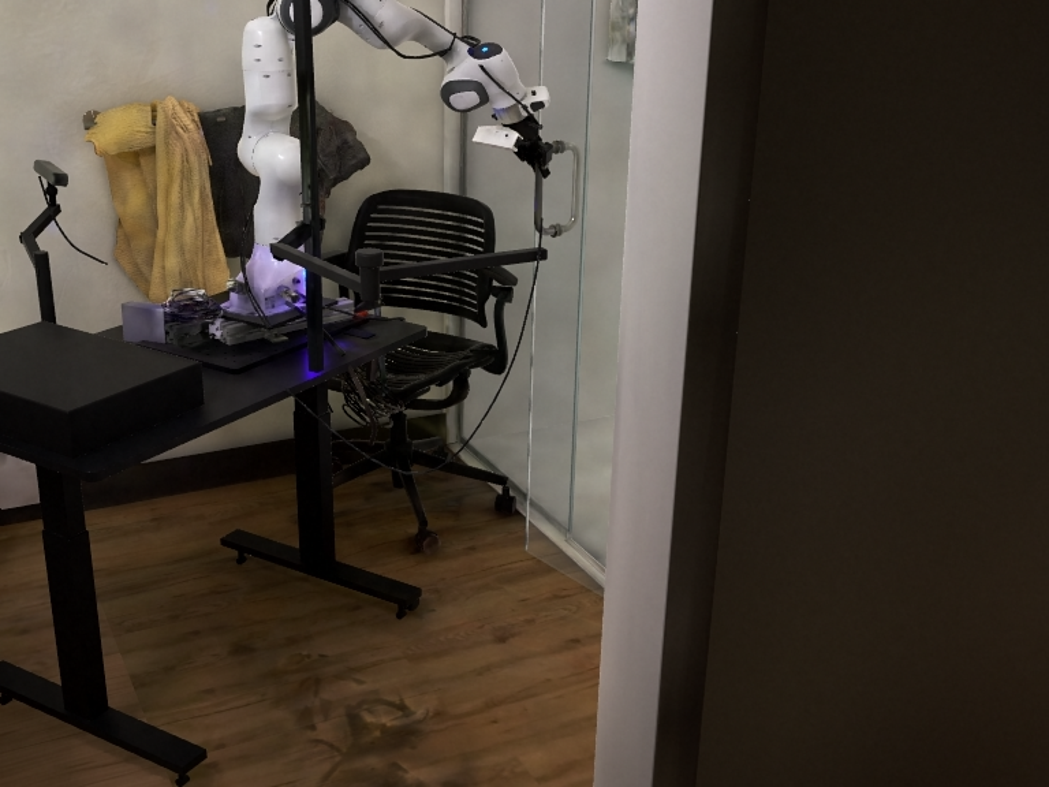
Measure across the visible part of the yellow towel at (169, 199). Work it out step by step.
True span ≈ 26.7 cm
Edges: (116, 211), (211, 190)
Span in pixels = √((211 − 116)² + (211 − 190)²) = 97 px
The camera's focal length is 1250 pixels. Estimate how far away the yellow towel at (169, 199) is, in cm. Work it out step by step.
Depth = focal length × true span ÷ span in pixels = 1250 × 26.7 ÷ 97 = 344.1 cm
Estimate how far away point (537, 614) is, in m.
3.187
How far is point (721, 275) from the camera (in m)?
1.323
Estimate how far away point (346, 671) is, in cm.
292.7
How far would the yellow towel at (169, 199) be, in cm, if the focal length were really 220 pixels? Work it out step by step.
Depth = focal length × true span ÷ span in pixels = 220 × 26.7 ÷ 97 = 60.6 cm
